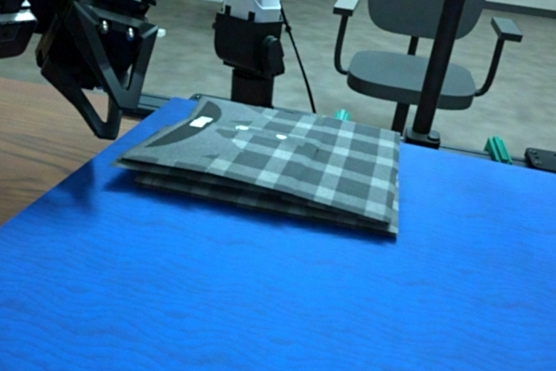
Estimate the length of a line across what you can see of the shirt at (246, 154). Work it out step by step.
Real size ≈ 21.4 cm
Opposite edges: (149, 136), (398, 183)
Size in pixels = sqrt((398 - 149)^2 + (183 - 136)^2) = 253 px
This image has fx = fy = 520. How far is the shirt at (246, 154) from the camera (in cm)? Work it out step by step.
Distance = focal length * real size / size in pixels = 520 * 21.4 / 253 = 44.0 cm
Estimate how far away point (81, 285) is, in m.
0.32
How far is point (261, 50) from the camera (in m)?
0.68
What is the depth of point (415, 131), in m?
0.75
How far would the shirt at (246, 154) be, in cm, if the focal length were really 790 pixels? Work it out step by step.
Distance = focal length * real size / size in pixels = 790 * 21.4 / 253 = 66.8 cm
